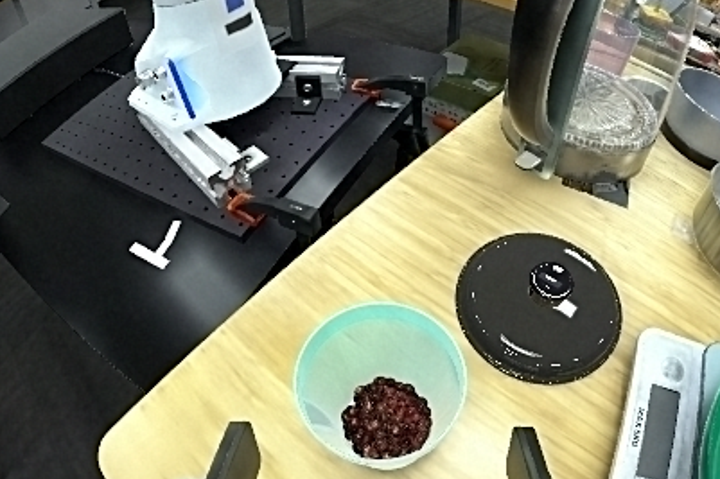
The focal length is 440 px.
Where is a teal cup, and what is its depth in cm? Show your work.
Location: (333, 365)
Opposite edges: (321, 442), (439, 324)
Span in pixels = sqrt((439 - 321)^2 + (442 - 324)^2) = 167 px
True span ≈ 7.7 cm
Distance = focal length * true span / span in pixels = 440 * 7.7 / 167 = 20.3 cm
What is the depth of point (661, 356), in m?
0.25
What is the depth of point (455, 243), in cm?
32.7
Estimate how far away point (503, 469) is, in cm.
22.9
